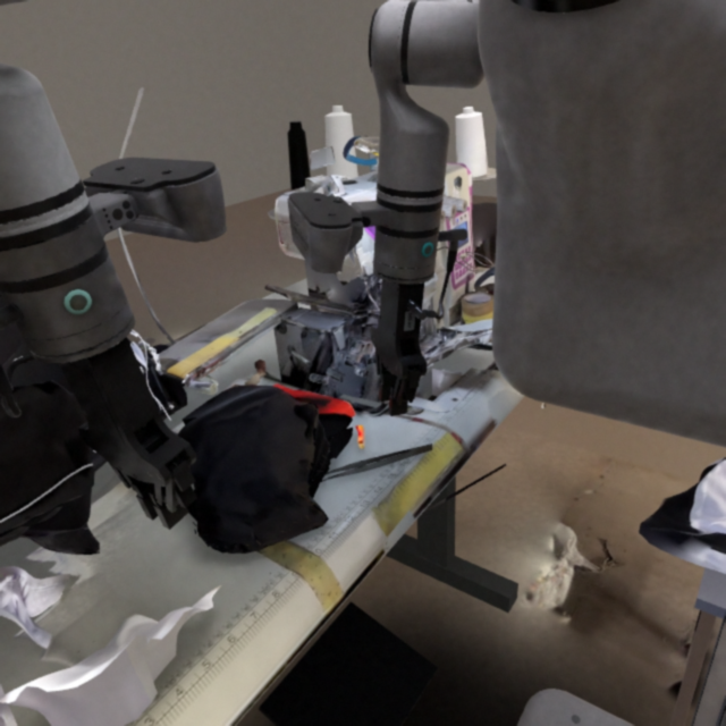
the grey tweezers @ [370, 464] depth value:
635 mm
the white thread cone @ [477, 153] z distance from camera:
1090 mm
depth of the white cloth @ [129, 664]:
391 mm
